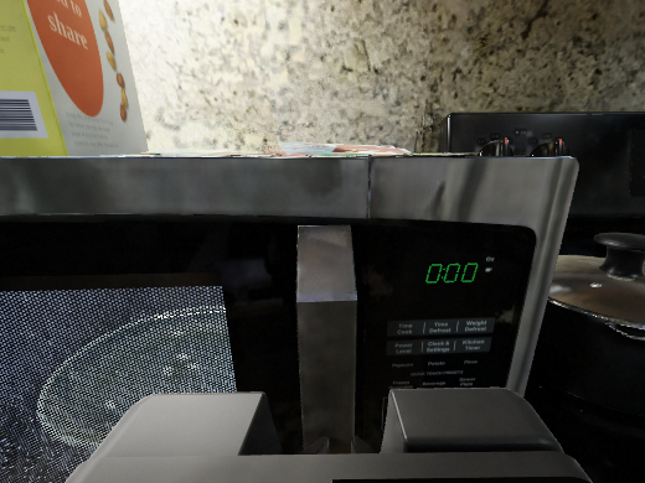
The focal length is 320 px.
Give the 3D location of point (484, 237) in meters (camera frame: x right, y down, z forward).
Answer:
(0.081, -0.001, 0.153)

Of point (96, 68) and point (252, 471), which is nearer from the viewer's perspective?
point (252, 471)

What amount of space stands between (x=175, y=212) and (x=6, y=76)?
137 millimetres

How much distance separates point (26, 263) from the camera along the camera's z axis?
0.499ft

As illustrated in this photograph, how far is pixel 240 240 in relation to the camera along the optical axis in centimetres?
15.0

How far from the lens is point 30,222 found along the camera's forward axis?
0.484 feet

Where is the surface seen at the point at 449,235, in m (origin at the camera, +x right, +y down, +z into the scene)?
(0.063, -0.001, 0.153)

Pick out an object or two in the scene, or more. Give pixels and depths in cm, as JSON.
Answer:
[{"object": "black pot", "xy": [631, 367], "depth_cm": 23.9}, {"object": "glass pot lid", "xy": [641, 310], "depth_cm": 24.8}]

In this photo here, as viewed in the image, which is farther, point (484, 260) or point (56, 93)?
point (56, 93)

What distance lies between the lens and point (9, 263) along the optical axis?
152 millimetres

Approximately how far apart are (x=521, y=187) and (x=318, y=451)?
0.142 m

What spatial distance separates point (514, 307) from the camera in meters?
0.162

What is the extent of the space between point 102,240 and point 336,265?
10.7 cm

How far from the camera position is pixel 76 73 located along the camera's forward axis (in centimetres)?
22.5

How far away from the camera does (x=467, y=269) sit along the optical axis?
0.157 m

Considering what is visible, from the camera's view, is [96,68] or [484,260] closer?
[484,260]

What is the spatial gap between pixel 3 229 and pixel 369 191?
0.530 feet

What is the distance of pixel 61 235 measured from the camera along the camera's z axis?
14.9cm
